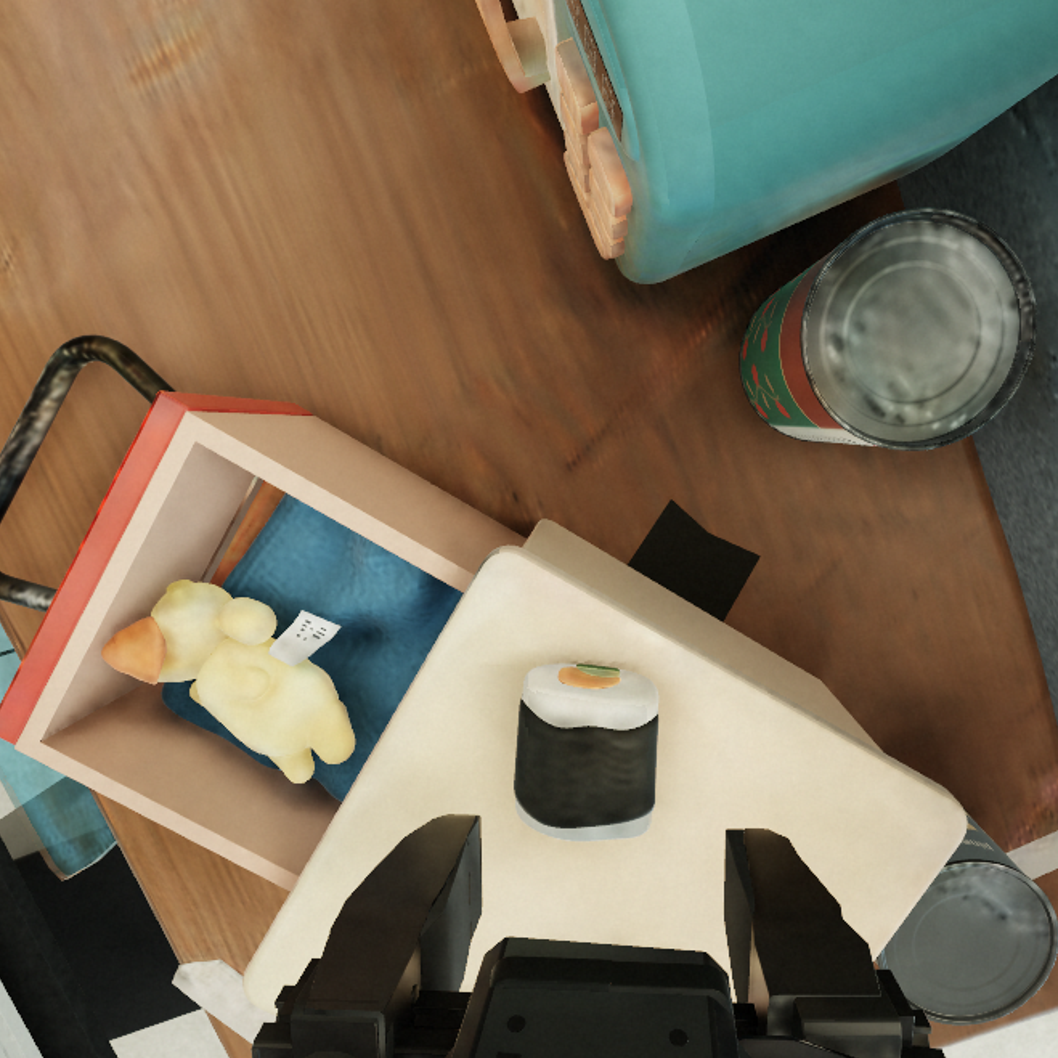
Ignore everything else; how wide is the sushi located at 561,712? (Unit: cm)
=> about 3.2 centimetres
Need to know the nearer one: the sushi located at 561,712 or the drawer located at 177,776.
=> the sushi
